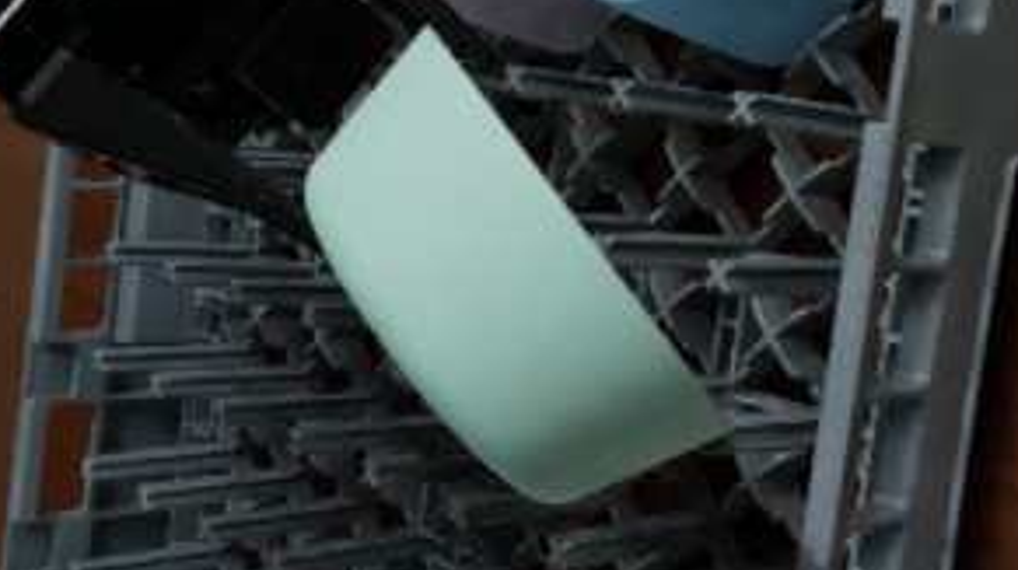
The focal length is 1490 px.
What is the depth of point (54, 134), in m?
0.335
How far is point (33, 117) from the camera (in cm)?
33.3
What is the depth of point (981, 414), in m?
0.512
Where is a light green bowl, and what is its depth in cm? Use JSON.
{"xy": [564, 389], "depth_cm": 30.6}
